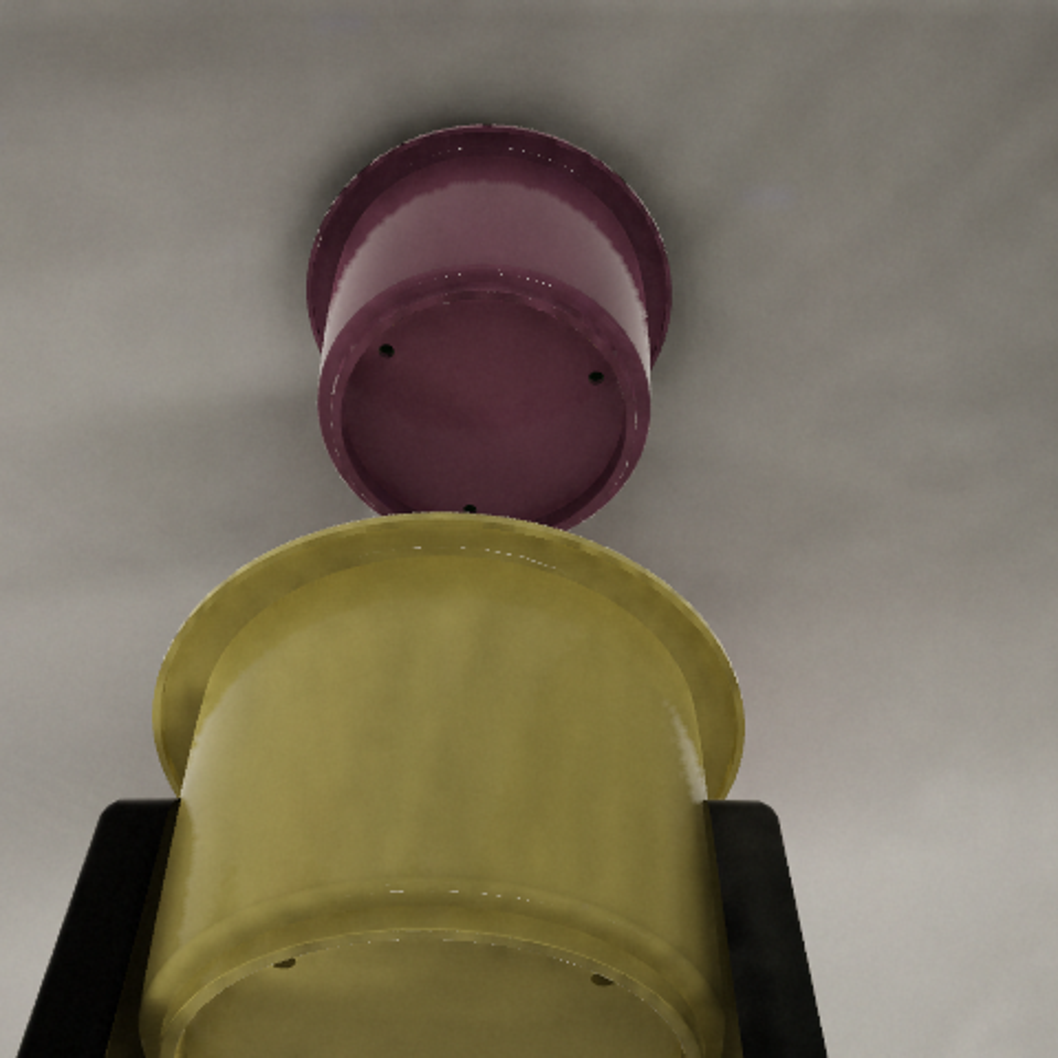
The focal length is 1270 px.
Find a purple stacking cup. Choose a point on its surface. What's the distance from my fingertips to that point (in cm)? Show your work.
Where the fingertips would meet: at (443, 831), depth ~ 12.9 cm
Purple stacking cup: at (552, 265), depth ~ 17.0 cm
Forward = object depth - fingertip depth = 17.0 - 12.9 = 4.1 cm
Right of the fingertips ~ 1.2 cm
Down from the fingertips ~ -6.6 cm
Distance = sqrt(forward**2 + right**2 + down**2) = sqrt(4.1**2 + 1.2**2 + (-6.6)**2) = 7.9 cm
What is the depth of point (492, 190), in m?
0.183
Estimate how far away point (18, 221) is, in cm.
21.0
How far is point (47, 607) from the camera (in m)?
0.262
